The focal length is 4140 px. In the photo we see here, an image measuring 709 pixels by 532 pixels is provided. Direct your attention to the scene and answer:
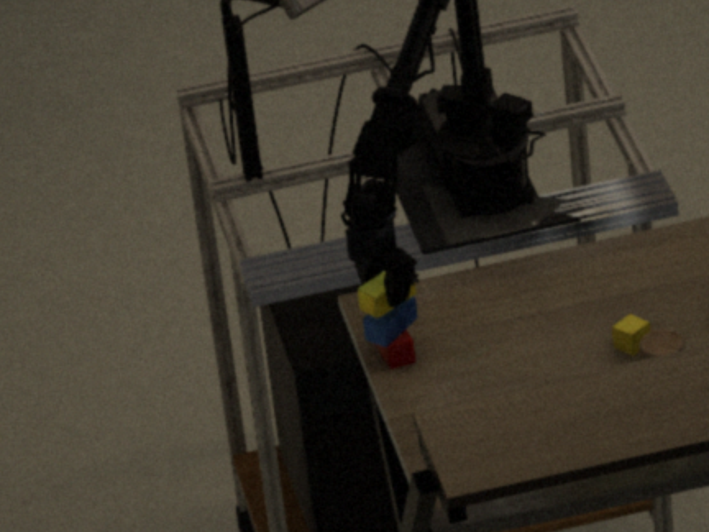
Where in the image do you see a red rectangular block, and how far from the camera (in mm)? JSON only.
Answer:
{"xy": [402, 357], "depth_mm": 4515}

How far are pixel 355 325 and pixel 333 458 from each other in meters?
0.467

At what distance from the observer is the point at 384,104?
14.466 feet

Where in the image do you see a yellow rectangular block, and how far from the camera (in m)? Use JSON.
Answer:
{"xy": [370, 304], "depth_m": 4.477}

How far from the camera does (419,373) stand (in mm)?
4511

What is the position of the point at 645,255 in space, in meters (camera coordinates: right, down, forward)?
(0.327, -0.012, 4.647)

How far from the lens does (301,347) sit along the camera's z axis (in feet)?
16.356

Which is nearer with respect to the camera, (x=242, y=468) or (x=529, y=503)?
(x=529, y=503)

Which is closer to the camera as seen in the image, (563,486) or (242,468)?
(563,486)

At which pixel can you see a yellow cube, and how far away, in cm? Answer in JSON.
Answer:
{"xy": [624, 337], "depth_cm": 449.0}

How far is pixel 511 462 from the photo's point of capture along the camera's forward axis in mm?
4160

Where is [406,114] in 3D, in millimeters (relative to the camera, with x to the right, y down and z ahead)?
(55, -161, 4395)

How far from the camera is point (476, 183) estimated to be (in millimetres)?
4691

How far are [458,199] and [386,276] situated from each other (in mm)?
296

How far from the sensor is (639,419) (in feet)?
13.767

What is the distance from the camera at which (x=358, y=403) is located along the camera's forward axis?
498.9 cm

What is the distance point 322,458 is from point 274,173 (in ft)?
1.283

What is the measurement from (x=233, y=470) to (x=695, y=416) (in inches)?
49.50

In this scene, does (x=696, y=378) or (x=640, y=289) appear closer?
(x=696, y=378)

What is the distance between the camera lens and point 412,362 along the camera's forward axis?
4.523 meters
